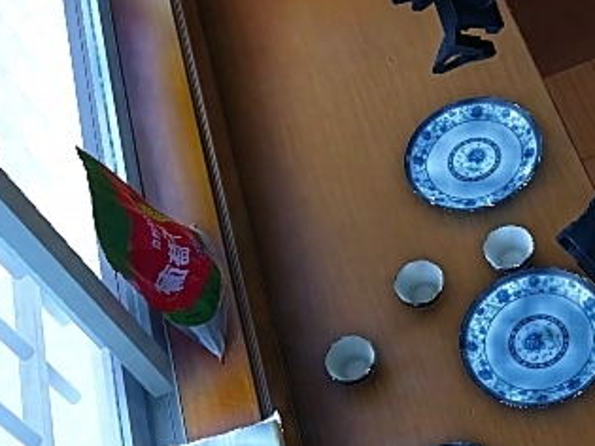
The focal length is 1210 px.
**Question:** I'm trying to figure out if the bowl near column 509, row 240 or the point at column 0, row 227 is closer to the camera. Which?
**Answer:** the point at column 0, row 227

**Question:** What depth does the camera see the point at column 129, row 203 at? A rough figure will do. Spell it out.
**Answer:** one hundred thirty-six centimetres

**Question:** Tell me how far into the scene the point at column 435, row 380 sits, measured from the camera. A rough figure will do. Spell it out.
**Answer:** one hundred thirty-nine centimetres

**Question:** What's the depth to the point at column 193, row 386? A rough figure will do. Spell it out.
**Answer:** one hundred thirty-eight centimetres

